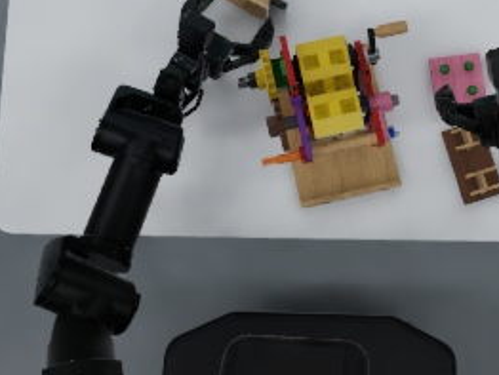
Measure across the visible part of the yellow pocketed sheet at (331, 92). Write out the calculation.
Physical size ≈ 14.8 cm
Edges: (319, 39), (340, 132)
Size in the image = √((340 − 319)² + (132 − 39)²) = 95 px
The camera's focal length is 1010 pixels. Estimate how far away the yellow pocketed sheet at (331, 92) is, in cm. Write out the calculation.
Distance = focal length × physical size ÷ size in the image = 1010 × 14.8 ÷ 95 = 157.3 cm
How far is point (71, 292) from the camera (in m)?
1.33
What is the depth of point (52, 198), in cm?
166.9
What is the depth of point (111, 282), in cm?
136.6
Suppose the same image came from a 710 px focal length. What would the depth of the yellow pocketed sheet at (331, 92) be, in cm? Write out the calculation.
Distance = focal length × physical size ÷ size in the image = 710 × 14.8 ÷ 95 = 110.6 cm
